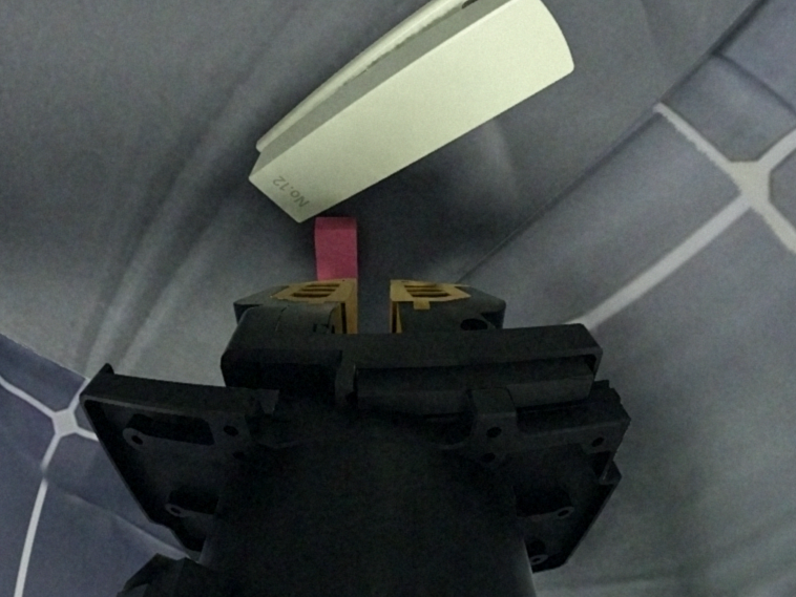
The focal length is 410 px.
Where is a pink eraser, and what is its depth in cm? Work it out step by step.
Location: (342, 235)
Endpoints: (316, 249), (356, 249)
Apparent size = 356 - 316 = 40 px
True size ~ 1.9 cm
Depth = focal length * true size / apparent size = 410 * 1.9 / 40 = 19.5 cm
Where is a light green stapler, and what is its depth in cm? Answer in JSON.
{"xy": [381, 96], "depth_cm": 11.1}
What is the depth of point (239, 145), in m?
0.167
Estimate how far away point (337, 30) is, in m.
0.138
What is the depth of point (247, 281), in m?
0.219
